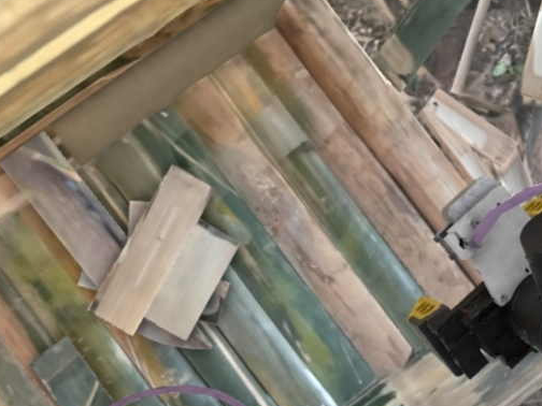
- depth at the spot at column 518, row 216: 0.88 meters
- distance from the pale bamboo offcut at column 196, row 262 to the pointed bamboo slat at column 70, row 218: 0.14 meters
- 3D dist the spot at column 87, row 86 to the bamboo scrap at column 73, row 399: 0.32 meters
- est. distance the spot at column 255, row 377 to the spot at column 518, row 216: 0.52 meters
